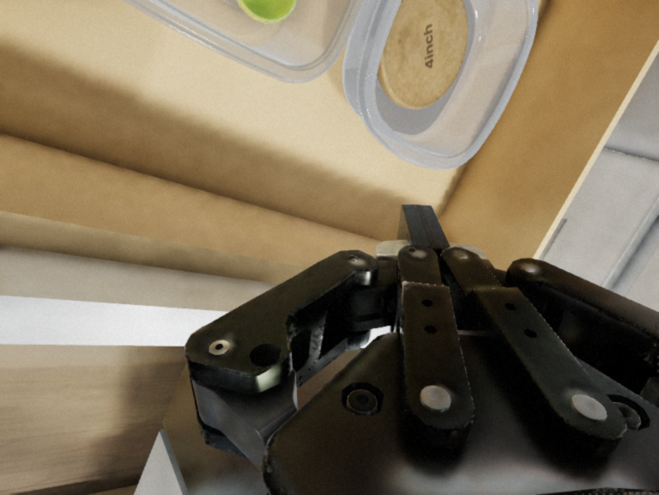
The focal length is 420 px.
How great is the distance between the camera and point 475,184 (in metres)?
0.455

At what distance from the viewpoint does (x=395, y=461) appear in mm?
69

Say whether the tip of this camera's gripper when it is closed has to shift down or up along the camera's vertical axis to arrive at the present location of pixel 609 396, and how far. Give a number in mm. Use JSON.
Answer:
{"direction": "down", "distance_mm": 37}

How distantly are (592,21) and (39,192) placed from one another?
1.544 feet

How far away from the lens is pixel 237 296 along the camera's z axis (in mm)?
194

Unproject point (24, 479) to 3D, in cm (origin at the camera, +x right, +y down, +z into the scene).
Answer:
(-84.1, 64.0, 115.4)

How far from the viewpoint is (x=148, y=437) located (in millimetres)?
1339

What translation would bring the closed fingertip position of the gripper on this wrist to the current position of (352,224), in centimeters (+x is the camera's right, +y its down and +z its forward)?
(-1.1, -1.5, 23.9)

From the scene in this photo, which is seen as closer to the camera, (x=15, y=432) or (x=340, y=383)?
(x=340, y=383)

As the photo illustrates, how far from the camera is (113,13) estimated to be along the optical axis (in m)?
0.234

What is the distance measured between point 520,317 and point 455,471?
0.040 meters

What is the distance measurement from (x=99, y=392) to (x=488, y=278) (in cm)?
131.7

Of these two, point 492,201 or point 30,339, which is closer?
point 30,339

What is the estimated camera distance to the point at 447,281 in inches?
4.70

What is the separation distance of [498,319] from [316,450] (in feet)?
0.161

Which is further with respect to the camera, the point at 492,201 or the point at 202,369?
the point at 492,201

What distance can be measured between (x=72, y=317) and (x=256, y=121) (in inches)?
8.12

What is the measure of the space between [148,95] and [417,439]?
261mm

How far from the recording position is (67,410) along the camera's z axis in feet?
3.728

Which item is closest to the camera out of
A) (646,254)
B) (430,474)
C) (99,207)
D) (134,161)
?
(430,474)

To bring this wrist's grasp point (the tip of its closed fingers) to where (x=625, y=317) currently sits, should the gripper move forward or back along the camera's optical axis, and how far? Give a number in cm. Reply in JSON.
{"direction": "back", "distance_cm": 6.8}

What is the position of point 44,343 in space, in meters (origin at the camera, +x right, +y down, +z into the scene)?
(-0.095, 0.032, 0.140)

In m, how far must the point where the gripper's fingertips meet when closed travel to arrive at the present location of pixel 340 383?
0.097

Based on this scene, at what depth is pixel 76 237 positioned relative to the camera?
0.163 meters

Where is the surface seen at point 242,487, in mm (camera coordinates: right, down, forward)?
(-175, 481, 839)

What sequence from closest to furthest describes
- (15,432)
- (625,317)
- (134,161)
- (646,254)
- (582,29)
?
(625,317), (134,161), (582,29), (646,254), (15,432)

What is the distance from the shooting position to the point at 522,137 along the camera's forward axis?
0.426 meters
